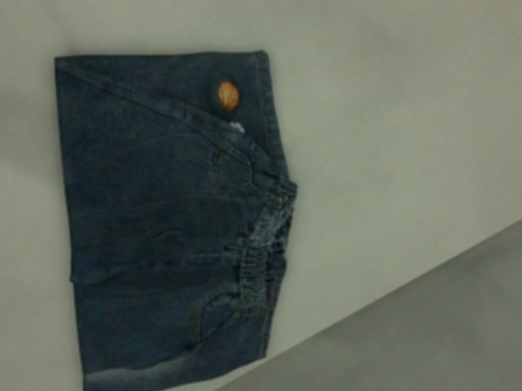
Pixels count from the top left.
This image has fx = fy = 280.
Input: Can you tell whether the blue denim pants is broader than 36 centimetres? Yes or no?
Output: no
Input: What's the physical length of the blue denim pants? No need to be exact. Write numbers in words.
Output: forty-two centimetres
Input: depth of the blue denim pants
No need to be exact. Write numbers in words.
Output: thirty-one centimetres
